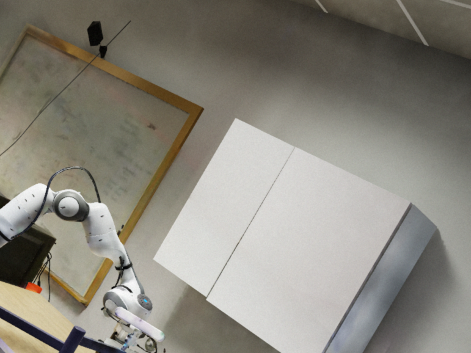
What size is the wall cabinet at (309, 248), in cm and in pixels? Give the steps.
True size ≈ 75.6 cm
Opposite edges: (258, 336), (354, 174)
Size in pixels = sqrt((354 - 258)^2 + (336 - 174)^2) = 188 px
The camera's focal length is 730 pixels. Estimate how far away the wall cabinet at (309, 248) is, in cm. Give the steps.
Depth = focal length * true size / size in pixels = 730 * 75.6 / 188 = 293.6 cm
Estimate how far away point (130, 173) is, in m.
4.013
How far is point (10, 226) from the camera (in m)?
2.510
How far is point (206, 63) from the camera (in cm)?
397.0
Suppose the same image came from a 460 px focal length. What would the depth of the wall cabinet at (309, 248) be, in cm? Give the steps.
Depth = focal length * true size / size in pixels = 460 * 75.6 / 188 = 185.0 cm
